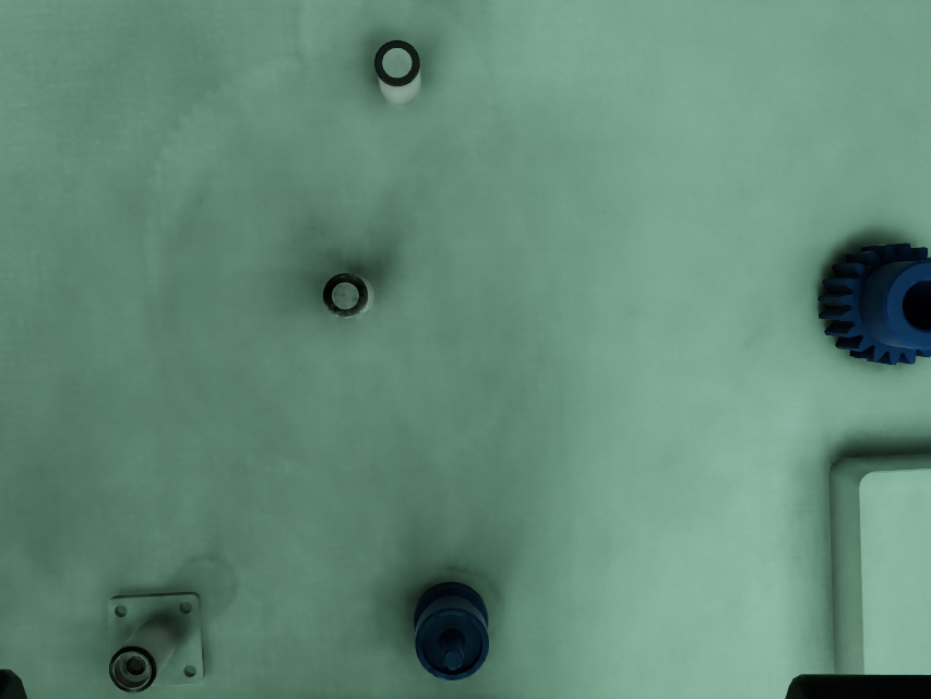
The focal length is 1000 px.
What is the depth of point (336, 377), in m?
0.19
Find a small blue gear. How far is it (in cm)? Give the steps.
Pixel: (867, 310)
Endpoints: (894, 244), (894, 364)
Apparent size = 364 − 244 = 120 px
True size ≈ 2.2 cm
Distance = focal length × true size / apparent size = 1000 × 2.2 / 120 = 18.3 cm
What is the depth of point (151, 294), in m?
0.19
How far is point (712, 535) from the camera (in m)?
0.19
